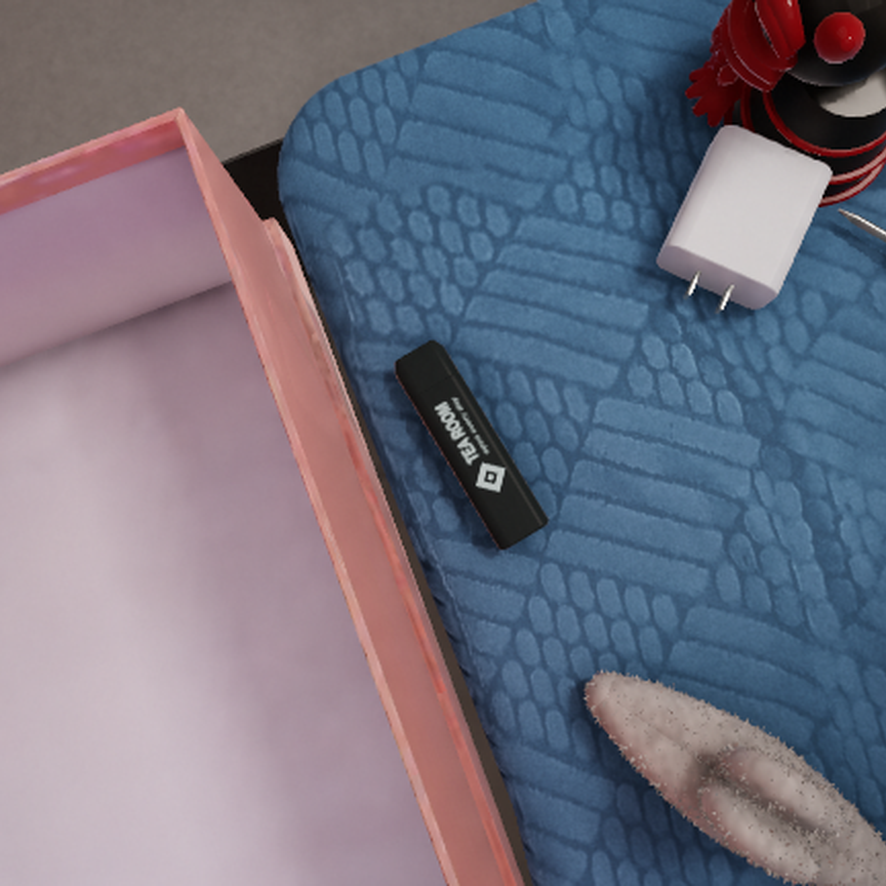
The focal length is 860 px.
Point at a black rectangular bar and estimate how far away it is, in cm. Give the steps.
Pixel: (511, 513)
Endpoints: (413, 350), (525, 537)
Span in the image = √((525 − 413)² + (537 − 350)²) = 218 px
Actual span ≈ 7.9 cm
Depth = focal length × actual span ÷ span in the image = 860 × 7.9 ÷ 218 = 31.2 cm
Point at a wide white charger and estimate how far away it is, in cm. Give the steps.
Pixel: (759, 238)
Endpoints: (710, 290), (777, 143)
Span in the image = √((777 − 710)² + (290 − 143)²) = 162 px
Actual span ≈ 5.5 cm
Depth = focal length × actual span ÷ span in the image = 860 × 5.5 ÷ 162 = 29.2 cm
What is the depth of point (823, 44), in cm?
25.2
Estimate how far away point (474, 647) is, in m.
0.316
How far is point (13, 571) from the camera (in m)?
0.318
